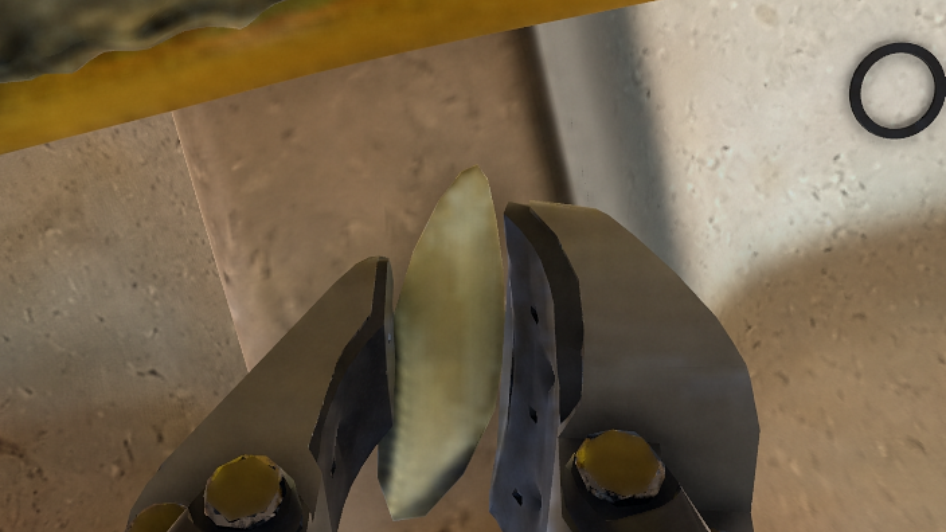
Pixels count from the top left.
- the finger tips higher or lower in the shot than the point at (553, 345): Higher
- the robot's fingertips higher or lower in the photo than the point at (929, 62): Lower
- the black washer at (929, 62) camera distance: 41.8 cm
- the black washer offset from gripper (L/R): Right: 23.7 cm
